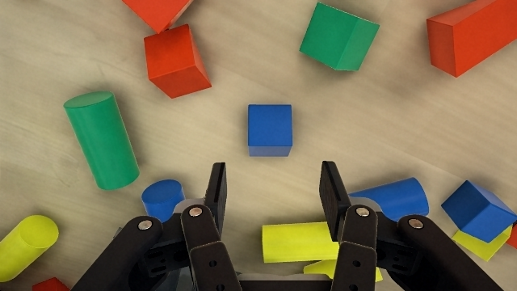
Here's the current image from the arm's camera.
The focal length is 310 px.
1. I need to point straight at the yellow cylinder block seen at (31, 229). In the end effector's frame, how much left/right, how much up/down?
Left 7 inches / down 3 inches
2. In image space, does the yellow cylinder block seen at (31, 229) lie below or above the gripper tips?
Below
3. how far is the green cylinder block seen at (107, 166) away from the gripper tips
Approx. 4 inches
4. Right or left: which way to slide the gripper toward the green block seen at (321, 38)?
Right
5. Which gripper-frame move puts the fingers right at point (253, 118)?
Left 0 inches / up 0 inches / forward 2 inches
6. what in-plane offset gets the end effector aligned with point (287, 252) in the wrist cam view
Right 1 inch / down 4 inches
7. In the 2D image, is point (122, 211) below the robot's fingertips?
Yes
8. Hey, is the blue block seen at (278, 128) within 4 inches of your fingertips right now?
Yes
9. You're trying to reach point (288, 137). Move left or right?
Right
